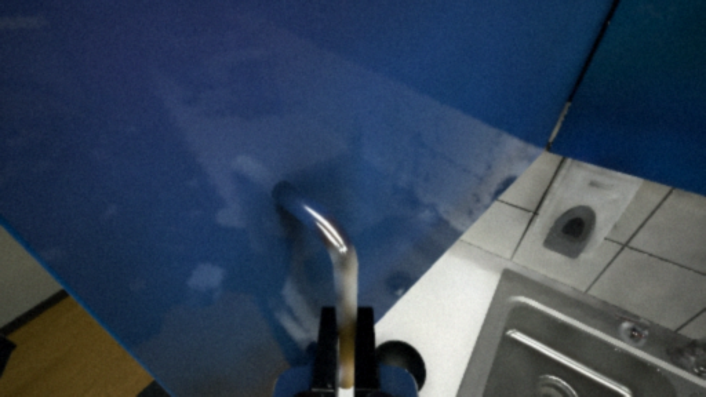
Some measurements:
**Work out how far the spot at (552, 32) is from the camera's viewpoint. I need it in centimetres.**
It's 20.9 centimetres away.

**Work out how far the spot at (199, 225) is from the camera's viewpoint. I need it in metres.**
Roughly 0.080 metres from the viewpoint.

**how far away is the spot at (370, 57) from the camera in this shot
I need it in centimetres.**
Somewhere near 9.6 centimetres.

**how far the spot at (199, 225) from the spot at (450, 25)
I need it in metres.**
Approximately 0.111 metres.

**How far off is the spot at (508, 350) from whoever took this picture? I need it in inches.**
Close to 35.5 inches.

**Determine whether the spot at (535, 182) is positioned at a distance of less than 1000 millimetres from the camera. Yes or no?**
yes

